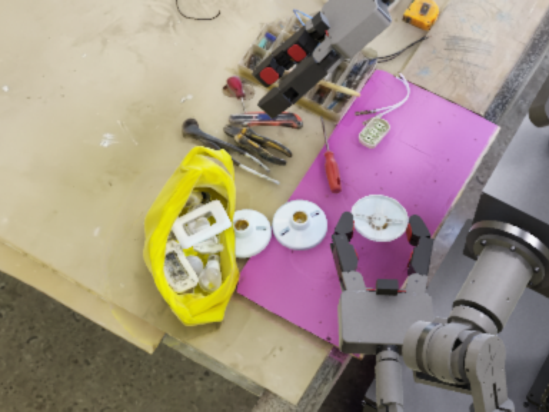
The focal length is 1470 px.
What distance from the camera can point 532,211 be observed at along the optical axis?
2.45 m

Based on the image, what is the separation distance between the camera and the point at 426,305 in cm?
278.3

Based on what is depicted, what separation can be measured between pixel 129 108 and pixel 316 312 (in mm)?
631

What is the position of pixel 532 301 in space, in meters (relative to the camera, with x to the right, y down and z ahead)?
(0.586, 0.216, 3.330)

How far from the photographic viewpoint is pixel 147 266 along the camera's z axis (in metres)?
2.95

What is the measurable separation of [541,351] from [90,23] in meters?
1.25

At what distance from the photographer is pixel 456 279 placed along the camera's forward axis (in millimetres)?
3350

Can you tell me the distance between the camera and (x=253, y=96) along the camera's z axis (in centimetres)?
320.1

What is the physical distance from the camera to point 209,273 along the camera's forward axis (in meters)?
2.95

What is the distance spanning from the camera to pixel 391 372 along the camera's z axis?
106.06 inches

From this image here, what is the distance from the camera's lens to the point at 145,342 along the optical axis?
293.3cm

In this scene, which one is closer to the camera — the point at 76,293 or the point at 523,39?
the point at 76,293

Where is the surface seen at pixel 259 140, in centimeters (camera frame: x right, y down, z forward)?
(-3.2, -13.9, 313.0)

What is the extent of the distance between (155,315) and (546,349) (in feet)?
3.00

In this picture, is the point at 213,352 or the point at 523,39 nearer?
the point at 213,352

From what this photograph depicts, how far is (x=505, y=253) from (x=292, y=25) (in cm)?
100.5

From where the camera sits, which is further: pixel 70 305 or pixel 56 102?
pixel 56 102
